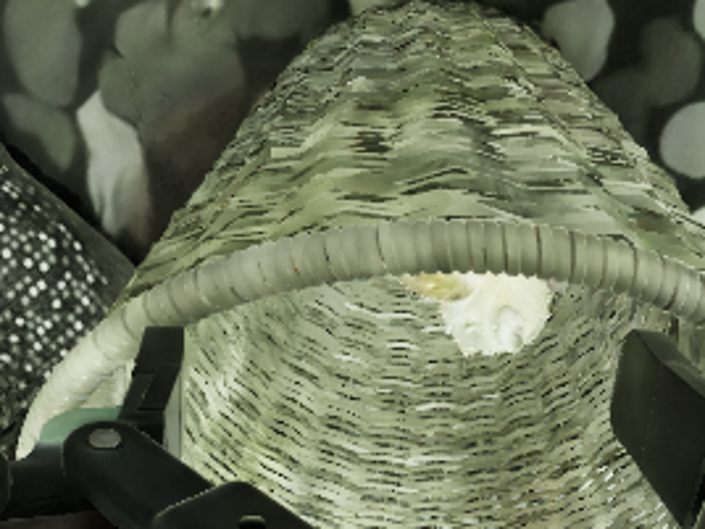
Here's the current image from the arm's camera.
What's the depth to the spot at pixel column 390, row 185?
8.9 inches
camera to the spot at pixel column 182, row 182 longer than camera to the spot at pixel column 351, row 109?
Yep
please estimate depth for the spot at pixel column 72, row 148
18.9 inches
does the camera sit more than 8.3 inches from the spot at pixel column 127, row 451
Nope
